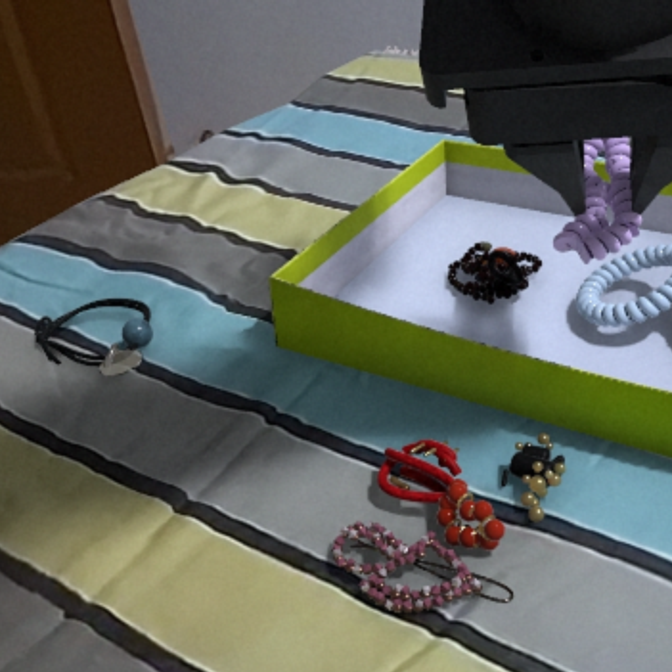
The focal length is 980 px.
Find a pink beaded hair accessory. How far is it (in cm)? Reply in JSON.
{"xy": [401, 594], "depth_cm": 30.3}
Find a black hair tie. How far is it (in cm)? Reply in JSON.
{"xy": [115, 364], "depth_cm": 41.9}
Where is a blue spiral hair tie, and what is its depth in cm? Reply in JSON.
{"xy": [586, 309], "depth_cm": 40.2}
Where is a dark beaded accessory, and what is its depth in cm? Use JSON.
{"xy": [491, 274], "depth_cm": 42.7}
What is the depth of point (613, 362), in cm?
39.0
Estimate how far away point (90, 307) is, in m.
0.457
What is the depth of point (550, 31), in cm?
25.2
